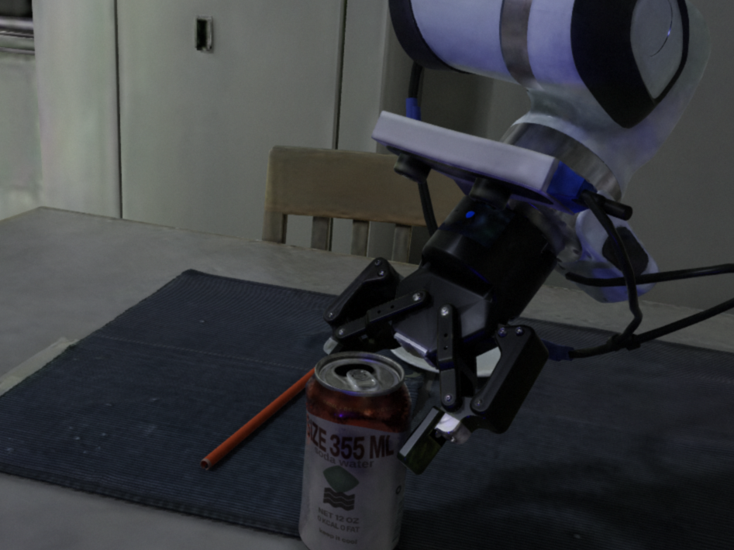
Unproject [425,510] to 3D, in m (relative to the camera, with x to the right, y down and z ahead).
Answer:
(0.041, 0.164, 0.539)

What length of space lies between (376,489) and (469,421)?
72 mm

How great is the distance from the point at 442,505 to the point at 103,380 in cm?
32.1

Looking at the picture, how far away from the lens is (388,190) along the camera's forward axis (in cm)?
112.7

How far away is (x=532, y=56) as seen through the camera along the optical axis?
0.437 m

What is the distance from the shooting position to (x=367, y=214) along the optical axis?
3.720 ft

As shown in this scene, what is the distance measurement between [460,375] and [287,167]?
732 mm

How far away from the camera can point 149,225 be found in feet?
3.710

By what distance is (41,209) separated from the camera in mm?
1164

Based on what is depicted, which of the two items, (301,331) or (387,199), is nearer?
(301,331)

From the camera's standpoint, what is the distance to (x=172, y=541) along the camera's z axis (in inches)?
19.29

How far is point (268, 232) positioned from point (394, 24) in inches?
26.16

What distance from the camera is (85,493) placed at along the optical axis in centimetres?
52.7

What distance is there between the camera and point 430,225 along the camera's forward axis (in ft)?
1.899

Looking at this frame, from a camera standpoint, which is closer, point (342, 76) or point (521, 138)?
point (521, 138)

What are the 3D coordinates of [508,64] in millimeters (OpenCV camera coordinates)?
(84, -125, 457)

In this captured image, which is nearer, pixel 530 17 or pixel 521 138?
pixel 530 17
